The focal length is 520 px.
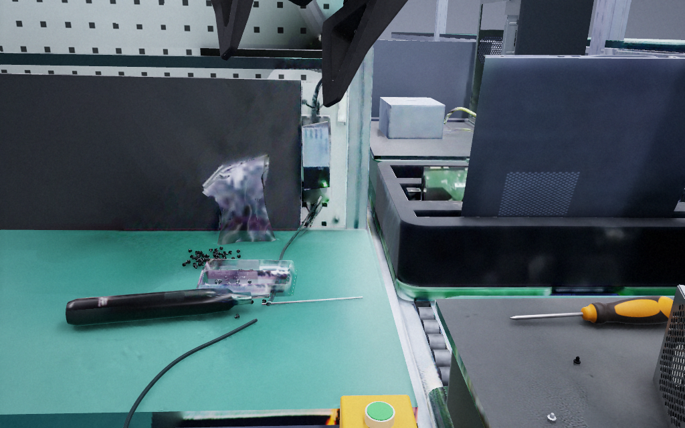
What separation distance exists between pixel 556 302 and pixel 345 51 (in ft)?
1.19

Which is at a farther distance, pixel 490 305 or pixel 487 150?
pixel 487 150

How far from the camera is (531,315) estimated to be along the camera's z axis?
498mm

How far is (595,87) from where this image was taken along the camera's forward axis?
2.266ft

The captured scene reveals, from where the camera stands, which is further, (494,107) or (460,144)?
(460,144)

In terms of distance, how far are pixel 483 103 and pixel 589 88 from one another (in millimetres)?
138

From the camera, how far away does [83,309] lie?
0.64m

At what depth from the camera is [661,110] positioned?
2.329ft

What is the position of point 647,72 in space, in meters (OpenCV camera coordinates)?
(0.396, -0.184, 0.679)

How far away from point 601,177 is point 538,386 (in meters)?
0.47

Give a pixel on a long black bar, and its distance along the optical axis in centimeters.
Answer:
[308, 55], 85.3 centimeters

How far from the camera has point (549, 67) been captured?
675 millimetres

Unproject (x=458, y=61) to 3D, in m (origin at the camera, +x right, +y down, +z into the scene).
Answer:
(0.354, -0.465, 1.598)

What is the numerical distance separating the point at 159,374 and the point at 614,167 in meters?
0.67

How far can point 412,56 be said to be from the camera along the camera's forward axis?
5.195 ft

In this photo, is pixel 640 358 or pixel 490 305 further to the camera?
pixel 490 305

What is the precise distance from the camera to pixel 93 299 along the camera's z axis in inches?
25.42

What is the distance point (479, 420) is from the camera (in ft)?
1.43

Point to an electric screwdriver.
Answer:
[167,309]

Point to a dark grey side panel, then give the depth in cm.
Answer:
(525,128), 72.4 cm

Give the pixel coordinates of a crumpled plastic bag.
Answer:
(249, 210)
